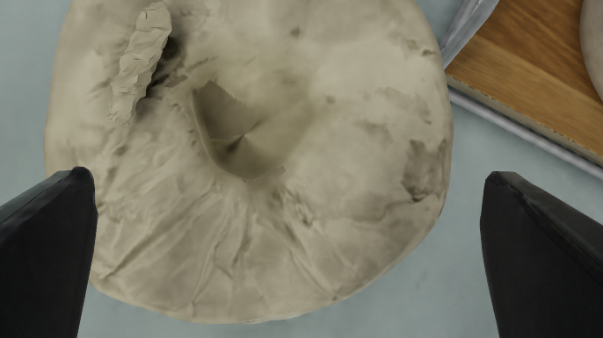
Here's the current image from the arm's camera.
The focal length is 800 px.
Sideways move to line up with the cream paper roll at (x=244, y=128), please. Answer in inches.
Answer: left by 0.5
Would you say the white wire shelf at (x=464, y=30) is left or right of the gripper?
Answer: right
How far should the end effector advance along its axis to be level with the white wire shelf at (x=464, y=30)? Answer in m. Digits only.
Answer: 0.110
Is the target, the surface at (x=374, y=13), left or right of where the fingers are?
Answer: right
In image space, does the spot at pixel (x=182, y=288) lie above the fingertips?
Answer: no
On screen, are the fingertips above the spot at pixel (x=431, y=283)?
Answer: yes
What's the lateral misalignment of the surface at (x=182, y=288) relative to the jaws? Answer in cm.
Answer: left by 2.6
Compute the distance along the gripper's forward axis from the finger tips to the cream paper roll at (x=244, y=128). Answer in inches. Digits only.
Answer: 2.4
